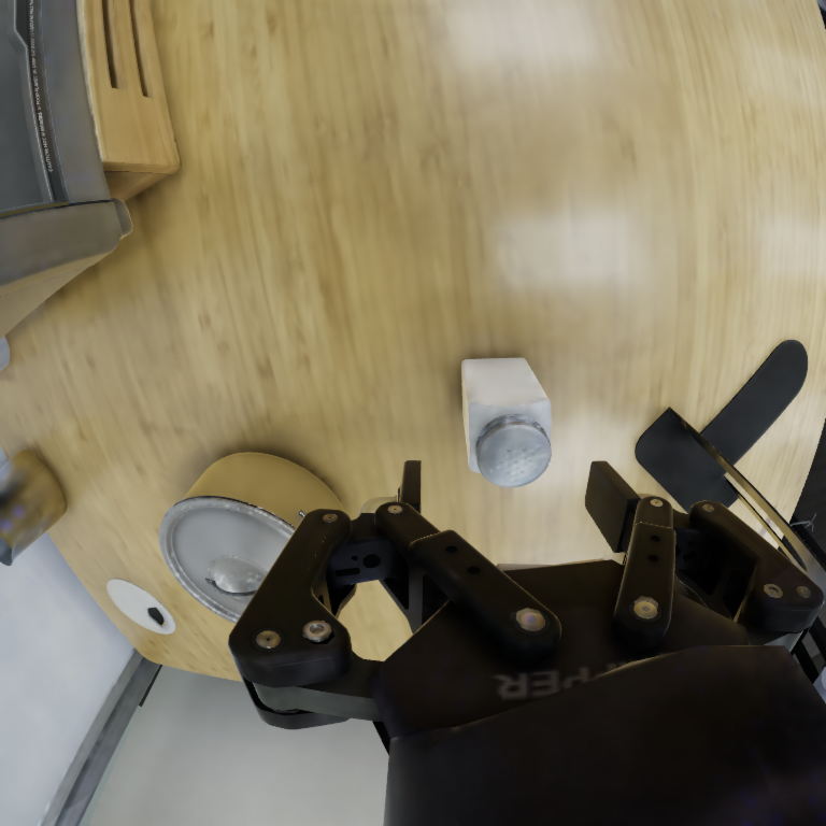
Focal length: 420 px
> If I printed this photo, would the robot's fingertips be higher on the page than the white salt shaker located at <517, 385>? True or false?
false
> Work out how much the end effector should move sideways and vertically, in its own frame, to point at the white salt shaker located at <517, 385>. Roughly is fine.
right 1 cm / up 3 cm
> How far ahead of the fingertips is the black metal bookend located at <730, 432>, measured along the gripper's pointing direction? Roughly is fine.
roughly 6 cm
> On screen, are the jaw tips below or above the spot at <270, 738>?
above
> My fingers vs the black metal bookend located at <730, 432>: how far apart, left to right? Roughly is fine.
right 17 cm
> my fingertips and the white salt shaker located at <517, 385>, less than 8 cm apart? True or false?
true
